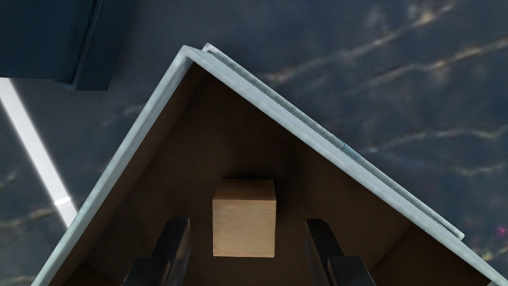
The TCP must translate sideways to align with the spot at 32,281, by 13 cm to the left.
The approach-axis offset between the TCP and the spot at 188,155 is 4 cm.
From the fingertips, the distance to the dark blue container at 89,71 comes to 10 cm.
The displacement from the fingertips to the light blue box at 233,64 in the end-effector frame is 1 cm to the left, 7 cm up and 1 cm forward.
